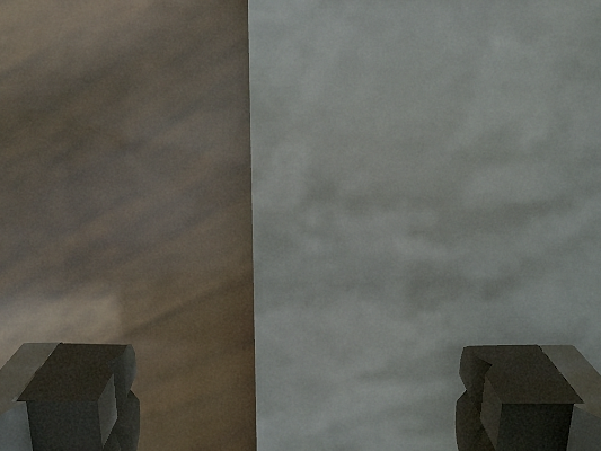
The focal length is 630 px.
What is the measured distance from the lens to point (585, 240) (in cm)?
10.1

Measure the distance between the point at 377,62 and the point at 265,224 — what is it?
30 millimetres

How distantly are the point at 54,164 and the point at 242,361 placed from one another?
4.5 cm

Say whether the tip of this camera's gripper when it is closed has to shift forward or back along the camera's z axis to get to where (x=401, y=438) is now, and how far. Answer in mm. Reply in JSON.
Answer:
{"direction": "forward", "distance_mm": 18}

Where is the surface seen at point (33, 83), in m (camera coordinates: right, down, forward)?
(-0.040, -0.021, 0.095)

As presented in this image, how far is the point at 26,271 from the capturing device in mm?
104

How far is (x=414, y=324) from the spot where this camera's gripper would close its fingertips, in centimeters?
2.3

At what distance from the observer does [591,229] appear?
101 millimetres

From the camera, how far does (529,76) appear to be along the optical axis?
0.09 metres

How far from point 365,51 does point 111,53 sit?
0.04m

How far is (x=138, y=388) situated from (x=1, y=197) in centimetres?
4.0

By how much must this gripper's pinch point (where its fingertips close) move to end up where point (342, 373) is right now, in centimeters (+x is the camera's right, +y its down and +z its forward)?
(0.7, 0.2, 1.4)

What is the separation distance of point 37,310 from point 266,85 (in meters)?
0.05

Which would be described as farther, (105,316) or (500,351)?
(105,316)

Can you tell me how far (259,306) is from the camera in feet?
0.34

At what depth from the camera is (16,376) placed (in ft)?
0.25

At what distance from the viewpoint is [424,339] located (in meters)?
0.11

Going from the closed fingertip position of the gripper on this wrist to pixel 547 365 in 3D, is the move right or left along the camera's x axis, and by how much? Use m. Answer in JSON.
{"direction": "right", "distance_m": 0.032}

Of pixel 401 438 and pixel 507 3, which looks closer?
pixel 507 3

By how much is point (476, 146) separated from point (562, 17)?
0.02 metres

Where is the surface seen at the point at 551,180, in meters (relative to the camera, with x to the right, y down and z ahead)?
(0.039, -0.007, 0.098)

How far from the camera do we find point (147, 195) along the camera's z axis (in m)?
0.10

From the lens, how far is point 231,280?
10.5 centimetres

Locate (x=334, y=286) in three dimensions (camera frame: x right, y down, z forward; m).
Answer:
(0.005, 0.010, 0.103)

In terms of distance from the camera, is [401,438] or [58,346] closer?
[58,346]
